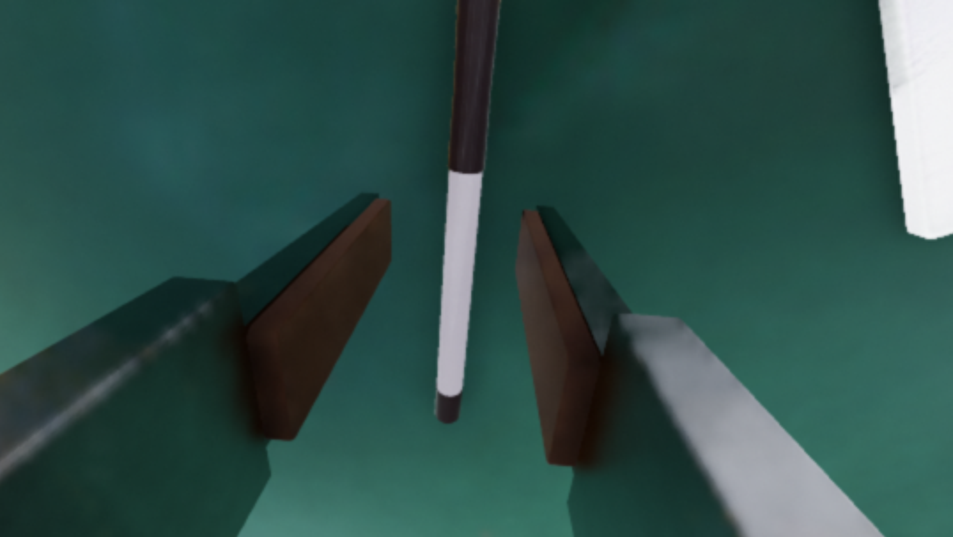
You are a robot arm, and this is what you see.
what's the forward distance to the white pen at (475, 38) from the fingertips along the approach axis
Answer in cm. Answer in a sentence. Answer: Projected onto the approach axis, the distance from the fingertips to the white pen at (475, 38) comes to 0.9 cm.
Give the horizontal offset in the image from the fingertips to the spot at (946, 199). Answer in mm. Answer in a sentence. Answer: Relative to the jaws, the side-to-side position of the spot at (946, 199) is 114 mm to the right.
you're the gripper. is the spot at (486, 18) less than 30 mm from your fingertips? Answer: no
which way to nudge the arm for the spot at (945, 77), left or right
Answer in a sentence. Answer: Relative to the gripper, the spot at (945, 77) is on the right.
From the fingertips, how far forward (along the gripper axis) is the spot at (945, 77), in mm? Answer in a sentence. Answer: Only counting the approach direction, the spot at (945, 77) is forward of the fingertip plane by 13 mm.
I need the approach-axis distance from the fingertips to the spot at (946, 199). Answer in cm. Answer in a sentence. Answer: To be level with the spot at (946, 199), the gripper must still advance 1.3 cm.
